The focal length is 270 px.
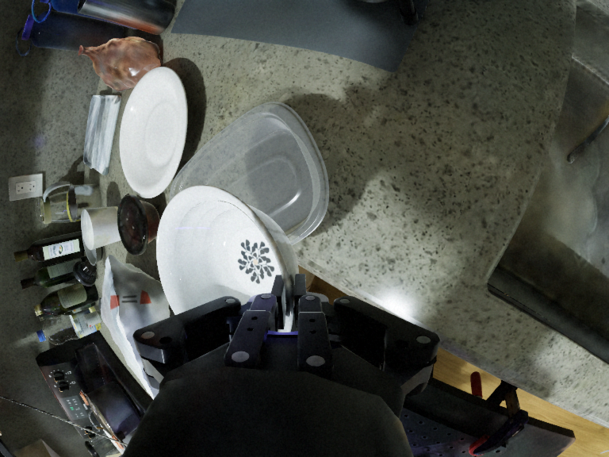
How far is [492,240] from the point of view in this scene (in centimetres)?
22.1

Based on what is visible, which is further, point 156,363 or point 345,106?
point 345,106

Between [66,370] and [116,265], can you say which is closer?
[116,265]

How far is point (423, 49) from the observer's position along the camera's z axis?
0.215 meters

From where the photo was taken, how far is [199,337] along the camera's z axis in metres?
0.113

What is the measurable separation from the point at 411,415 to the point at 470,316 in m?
0.166

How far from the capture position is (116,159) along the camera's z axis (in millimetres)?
502

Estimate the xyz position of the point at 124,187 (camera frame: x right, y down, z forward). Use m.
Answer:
(-0.399, -0.090, 0.499)

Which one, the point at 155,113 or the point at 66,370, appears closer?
the point at 155,113

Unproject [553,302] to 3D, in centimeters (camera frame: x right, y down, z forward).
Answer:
(40.9, 12.2, 29.6)

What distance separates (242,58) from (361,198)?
0.251m

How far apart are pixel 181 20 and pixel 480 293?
617 millimetres

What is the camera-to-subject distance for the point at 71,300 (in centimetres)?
62.4

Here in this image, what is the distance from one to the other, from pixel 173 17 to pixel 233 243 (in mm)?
470

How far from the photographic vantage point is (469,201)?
0.742 feet

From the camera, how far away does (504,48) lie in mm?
174

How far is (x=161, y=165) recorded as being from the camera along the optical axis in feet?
1.325
